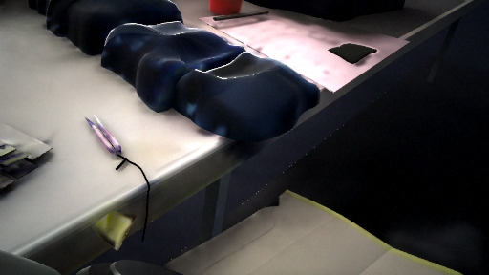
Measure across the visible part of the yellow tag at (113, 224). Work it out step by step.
Real size ≈ 3.4 cm
Edge pixels: (101, 218), (127, 233)
Size in pixels = sqrt((127 - 101)^2 + (233 - 218)^2) = 30 px
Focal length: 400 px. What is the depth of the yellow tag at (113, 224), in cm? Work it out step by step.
Distance = focal length * real size / size in pixels = 400 * 3.4 / 30 = 45.3 cm
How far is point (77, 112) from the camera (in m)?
0.625
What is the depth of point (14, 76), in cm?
68.7
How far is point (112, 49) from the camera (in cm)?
74.3
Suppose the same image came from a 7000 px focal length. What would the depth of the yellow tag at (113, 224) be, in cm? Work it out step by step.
Distance = focal length * real size / size in pixels = 7000 * 3.4 / 30 = 793.3 cm
